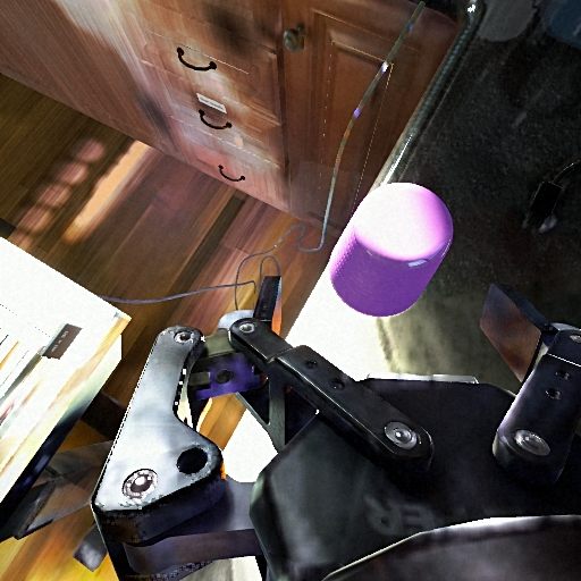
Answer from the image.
Question: Check: the surface at <274, 539> nearer than 0.09 metres to camera?
Answer: Yes

Question: How far is the surface at <224, 348> from where the picture was taken? Roughly is fine.
Answer: It's 0.11 metres away.

Question: depth of the purple cup at <369, 261>
Roughly is fine.
Answer: Its depth is about 0.22 metres.

